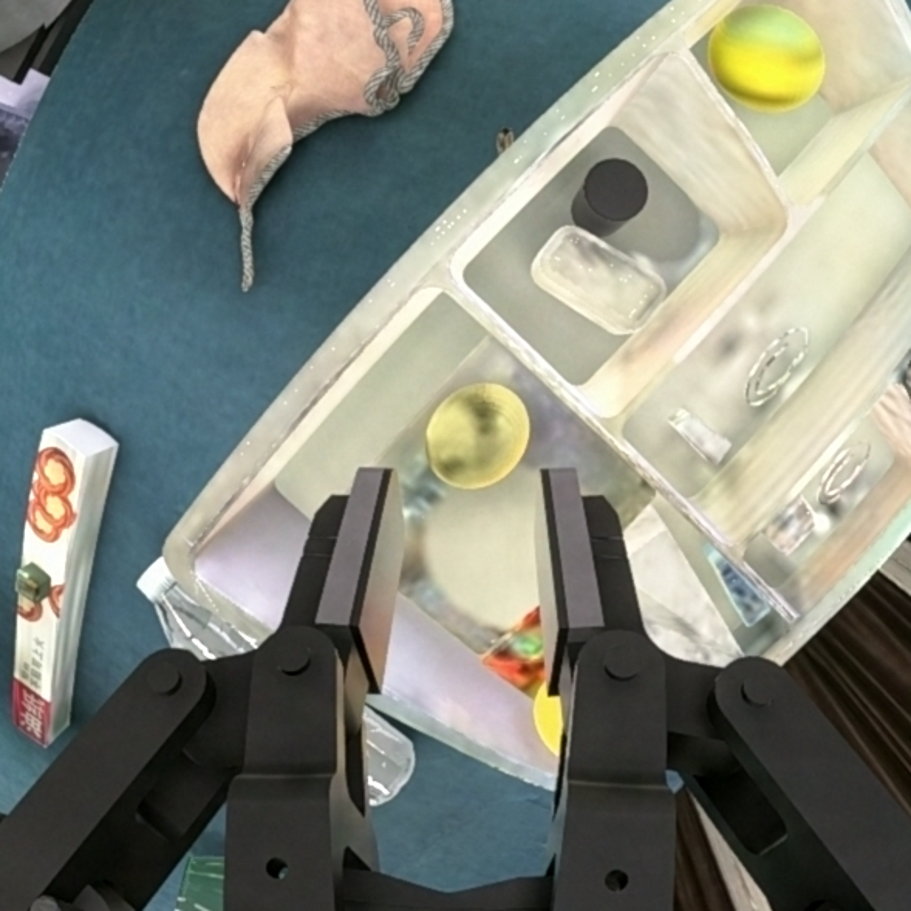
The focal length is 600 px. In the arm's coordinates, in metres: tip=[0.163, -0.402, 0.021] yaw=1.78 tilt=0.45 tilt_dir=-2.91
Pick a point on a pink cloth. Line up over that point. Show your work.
Pink cloth: pixel (311, 47)
Where the gripper would land: (474, 475)
Offset right in the picture ~ -0.101 m
Offset up in the picture ~ 0.194 m
Picture right, in the arm's axes = (cos(yaw), sin(yaw)) = (cos(1.78), sin(1.78)) = (-0.208, 0.978)
Picture up, in the arm's axes = (-sin(yaw), cos(yaw)) = (-0.978, -0.208)
Move = offset right * picture right + offset up * picture up = -0.101 * (-0.208, 0.978) + 0.194 * (-0.978, -0.208) = (-0.169, -0.139) m
New position = tip + move = (0.163, -0.402) + (-0.169, -0.139) = (-0.006, -0.541) m
Length of the move = sqrt((-0.169)**2 + (-0.139)**2) = 0.219 m
Lined up already (within 0.02 m)? 0.219 >= 0.02, so no
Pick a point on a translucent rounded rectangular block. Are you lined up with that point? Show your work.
Translucent rounded rectangular block: pixel (634, 302)
Where the gripper would land: (474, 475)
Offset right in the picture ~ 0.038 m
Offset up in the picture ~ 0.042 m
Picture right, in the arm's axes = (cos(yaw), sin(yaw)) = (cos(1.78), sin(1.78)) = (-0.208, 0.978)
Picture up, in the arm's axes = (-sin(yaw), cos(yaw)) = (-0.978, -0.208)
Move = offset right * picture right + offset up * picture up = 0.038 * (-0.208, 0.978) + 0.042 * (-0.978, -0.208) = (-0.049, 0.028) m
New position = tip + move = (0.163, -0.402) + (-0.049, 0.028) = (0.114, -0.374) m
Length of the move = sqrt((-0.049)**2 + 0.028**2) = 0.056 m
Lined up (within 0.02 m)? 0.056 >= 0.02, so no
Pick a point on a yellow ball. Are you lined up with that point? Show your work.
Yellow ball: pixel (740, 45)
Where the gripper would land: (474, 475)
Offset right in the picture ~ 0.066 m
Offset up in the picture ~ 0.110 m
Picture right, in the arm's axes = (cos(yaw), sin(yaw)) = (cos(1.78), sin(1.78)) = (-0.208, 0.978)
Picture up, in the arm's axes = (-sin(yaw), cos(yaw)) = (-0.978, -0.208)
Move = offset right * picture right + offset up * picture up = 0.066 * (-0.208, 0.978) + 0.110 * (-0.978, -0.208) = (-0.121, 0.042) m
New position = tip + move = (0.163, -0.402) + (-0.121, 0.042) = (0.042, -0.360) m
Length of the move = sqrt((-0.121)**2 + 0.042**2) = 0.128 m
Lined up (within 0.02 m)? 0.128 >= 0.02, so no
